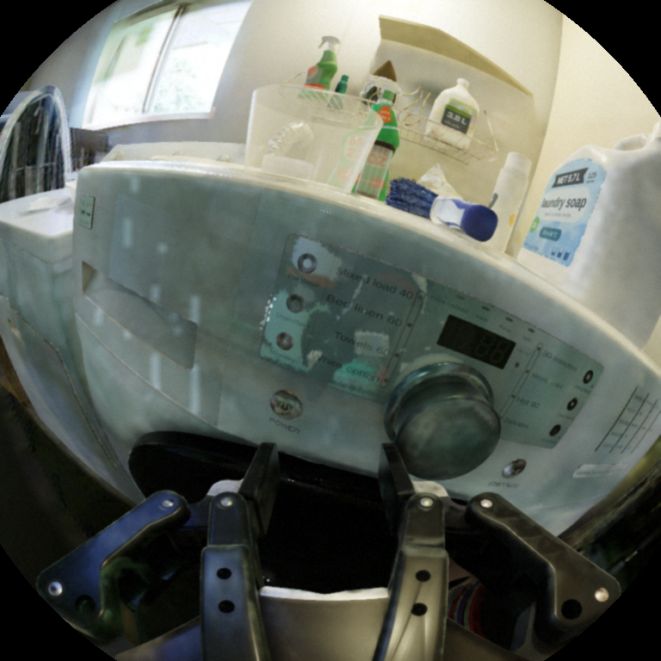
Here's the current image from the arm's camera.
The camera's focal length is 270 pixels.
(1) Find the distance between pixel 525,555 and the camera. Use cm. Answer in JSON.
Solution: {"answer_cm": 3.9}
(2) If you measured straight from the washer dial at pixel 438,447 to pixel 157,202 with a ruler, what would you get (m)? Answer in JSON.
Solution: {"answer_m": 0.196}
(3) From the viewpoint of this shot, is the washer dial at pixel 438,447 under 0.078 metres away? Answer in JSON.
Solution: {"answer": false}
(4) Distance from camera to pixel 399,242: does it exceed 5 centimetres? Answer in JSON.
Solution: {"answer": true}
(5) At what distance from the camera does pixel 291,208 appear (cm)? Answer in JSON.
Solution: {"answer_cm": 11.2}
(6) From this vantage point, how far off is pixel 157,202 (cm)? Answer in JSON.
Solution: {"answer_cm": 12.5}
